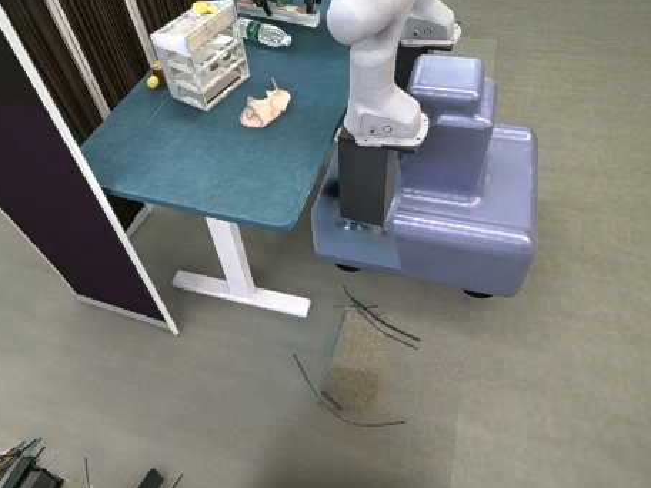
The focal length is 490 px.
As the crow flies, the spot at pixel (361, 159) to the pink cloth @ (270, 109) is 0.3 meters.
Looking at the spot at pixel (471, 137) and the spot at pixel (373, 94), the camera sits closer to the spot at pixel (373, 94).
The camera is separated from the pink cloth @ (270, 109) by 1.4 meters.
